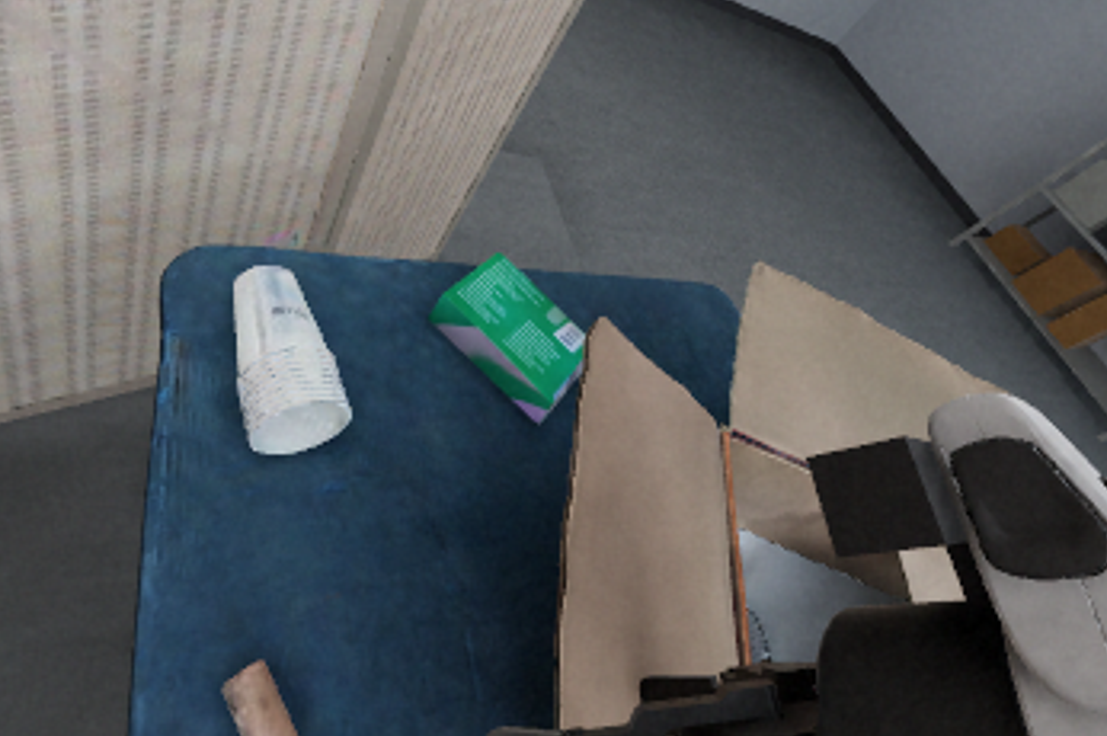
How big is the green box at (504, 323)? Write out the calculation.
True size ≈ 14.8 cm
Edge pixels: (461, 280), (569, 388)
Size in pixels = sqrt((569 - 461)^2 + (388 - 280)^2) = 153 px
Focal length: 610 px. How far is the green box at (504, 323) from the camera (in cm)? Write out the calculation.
Distance from the camera = focal length * true size / size in pixels = 610 * 14.8 / 153 = 59.0 cm
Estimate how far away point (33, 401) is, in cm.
97.9
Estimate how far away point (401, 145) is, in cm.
96.8
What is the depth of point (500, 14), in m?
0.90
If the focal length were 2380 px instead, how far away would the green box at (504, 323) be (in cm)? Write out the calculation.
Distance from the camera = focal length * true size / size in pixels = 2380 * 14.8 / 153 = 230.2 cm
